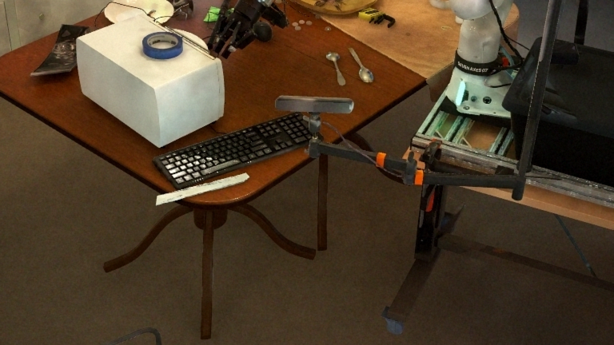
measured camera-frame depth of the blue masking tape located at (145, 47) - 2.6 meters.
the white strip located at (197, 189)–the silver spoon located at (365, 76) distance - 0.7 meters.
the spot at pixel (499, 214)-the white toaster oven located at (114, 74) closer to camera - The white toaster oven located at (114, 74).
